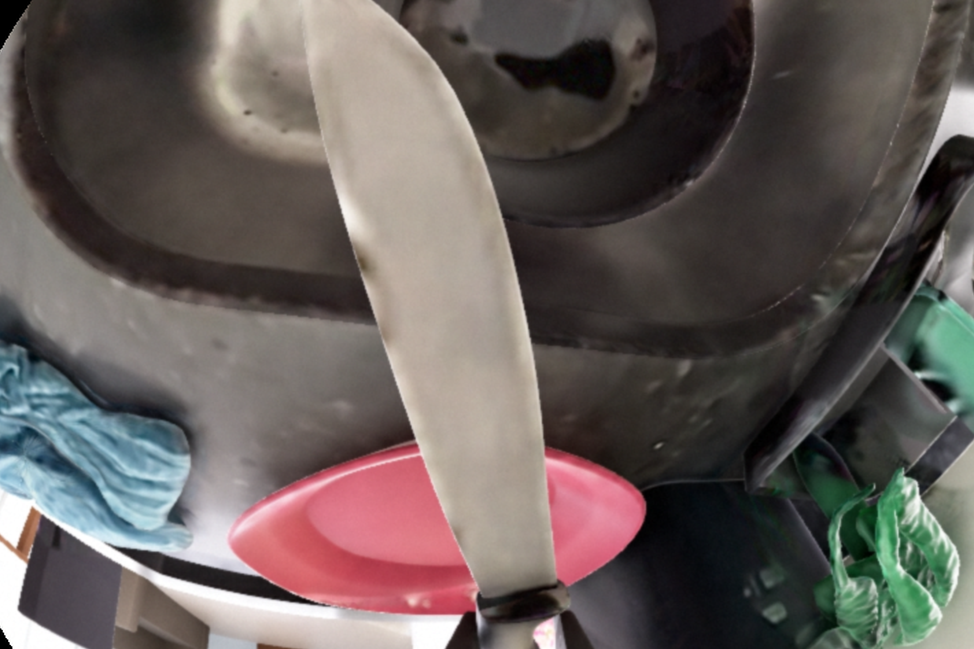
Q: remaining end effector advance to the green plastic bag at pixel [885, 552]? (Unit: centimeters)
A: 1.3
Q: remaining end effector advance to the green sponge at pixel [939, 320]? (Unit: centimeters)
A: 1.2
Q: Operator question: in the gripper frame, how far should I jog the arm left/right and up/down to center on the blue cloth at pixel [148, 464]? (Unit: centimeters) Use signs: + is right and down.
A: -13.5, -2.0
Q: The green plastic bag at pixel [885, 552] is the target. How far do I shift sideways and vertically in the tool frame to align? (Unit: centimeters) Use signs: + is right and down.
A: 15.9, 2.6
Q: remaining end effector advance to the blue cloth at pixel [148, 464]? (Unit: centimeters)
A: 2.3
